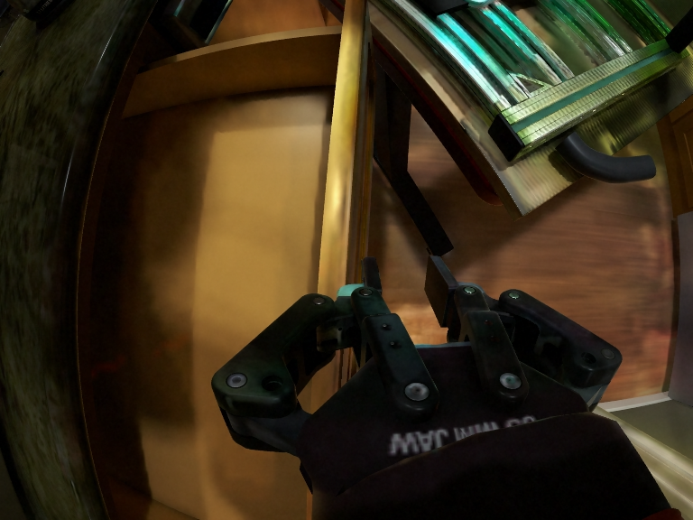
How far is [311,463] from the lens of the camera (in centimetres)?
6.2

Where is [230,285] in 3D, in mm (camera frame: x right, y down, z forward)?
(-125, 28, 329)

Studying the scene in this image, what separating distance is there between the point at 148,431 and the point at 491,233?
1062 mm

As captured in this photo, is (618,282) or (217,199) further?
(618,282)

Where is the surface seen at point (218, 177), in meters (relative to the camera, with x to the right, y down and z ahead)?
(-0.148, -0.096, 0.343)

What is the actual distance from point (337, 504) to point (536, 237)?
3.782 feet

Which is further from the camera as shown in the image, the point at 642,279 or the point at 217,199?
the point at 642,279

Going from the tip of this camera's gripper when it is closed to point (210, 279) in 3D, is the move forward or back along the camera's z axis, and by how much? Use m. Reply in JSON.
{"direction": "forward", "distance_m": 0.161}

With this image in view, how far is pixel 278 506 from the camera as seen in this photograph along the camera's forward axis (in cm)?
29.9

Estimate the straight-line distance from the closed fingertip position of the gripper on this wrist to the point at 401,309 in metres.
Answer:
0.885

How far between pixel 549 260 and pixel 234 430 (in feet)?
3.785

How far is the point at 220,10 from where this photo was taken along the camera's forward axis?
0.322m

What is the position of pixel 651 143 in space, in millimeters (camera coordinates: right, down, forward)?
(1376, -524, 914)

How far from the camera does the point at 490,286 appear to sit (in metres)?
0.992

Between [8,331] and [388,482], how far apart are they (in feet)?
1.231

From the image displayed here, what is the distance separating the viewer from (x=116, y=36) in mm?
200

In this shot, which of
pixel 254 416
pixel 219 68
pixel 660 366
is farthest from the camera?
pixel 660 366

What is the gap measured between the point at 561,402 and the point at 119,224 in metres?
0.482

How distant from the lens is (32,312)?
178 millimetres

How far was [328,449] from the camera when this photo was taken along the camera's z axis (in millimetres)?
63

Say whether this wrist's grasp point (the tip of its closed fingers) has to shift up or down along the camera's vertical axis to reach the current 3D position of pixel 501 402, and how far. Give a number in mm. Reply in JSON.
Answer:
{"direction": "down", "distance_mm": 29}

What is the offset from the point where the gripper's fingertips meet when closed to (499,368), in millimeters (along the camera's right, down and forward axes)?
(12, 22, -95)

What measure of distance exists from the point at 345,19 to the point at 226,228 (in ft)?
0.801

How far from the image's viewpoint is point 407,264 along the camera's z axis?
104.0 cm

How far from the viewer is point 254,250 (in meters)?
0.328

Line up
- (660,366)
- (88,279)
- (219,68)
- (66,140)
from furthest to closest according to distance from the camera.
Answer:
(660,366) → (219,68) → (88,279) → (66,140)

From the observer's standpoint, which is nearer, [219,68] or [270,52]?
[270,52]
